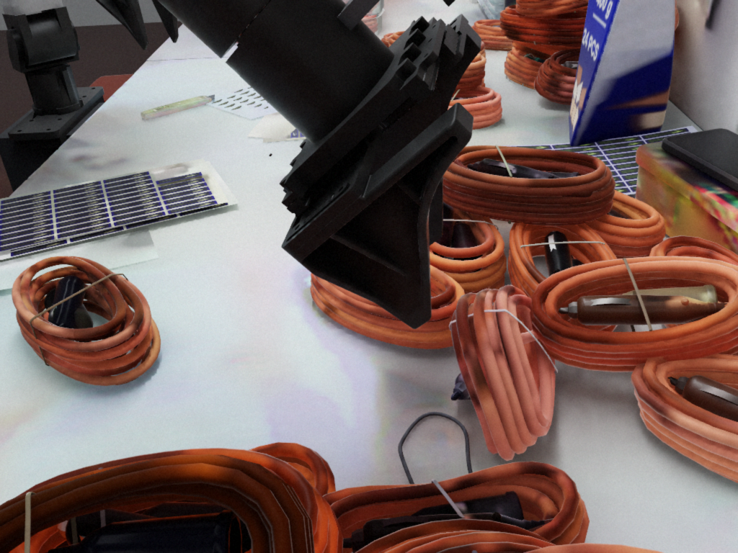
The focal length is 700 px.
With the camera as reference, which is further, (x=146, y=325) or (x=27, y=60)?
(x=27, y=60)

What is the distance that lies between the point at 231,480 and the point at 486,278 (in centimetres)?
35.0

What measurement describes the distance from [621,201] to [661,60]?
0.746 ft

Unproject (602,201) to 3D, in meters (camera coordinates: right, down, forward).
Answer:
(0.193, -0.062, 0.583)

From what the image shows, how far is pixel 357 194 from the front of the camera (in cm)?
29.4

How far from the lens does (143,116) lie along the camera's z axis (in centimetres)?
100.8

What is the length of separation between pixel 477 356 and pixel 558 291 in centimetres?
9.2

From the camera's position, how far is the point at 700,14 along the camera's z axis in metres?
0.866

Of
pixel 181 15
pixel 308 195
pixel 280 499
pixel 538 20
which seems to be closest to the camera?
pixel 280 499

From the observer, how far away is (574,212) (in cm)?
58.2

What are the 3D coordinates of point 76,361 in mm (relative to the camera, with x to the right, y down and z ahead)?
(-206, 60, 497)

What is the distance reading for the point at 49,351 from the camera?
1.643ft

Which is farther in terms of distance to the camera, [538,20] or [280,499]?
[538,20]

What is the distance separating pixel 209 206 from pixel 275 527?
53.6cm

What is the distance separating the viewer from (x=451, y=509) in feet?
1.209

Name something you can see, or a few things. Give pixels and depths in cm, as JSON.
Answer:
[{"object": "orange cable coil", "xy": [53, 345], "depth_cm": 49.8}, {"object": "blue label sheet", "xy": [45, 207], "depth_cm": 75.4}]

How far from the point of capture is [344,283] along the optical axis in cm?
33.4

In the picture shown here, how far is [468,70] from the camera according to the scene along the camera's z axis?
0.902 m
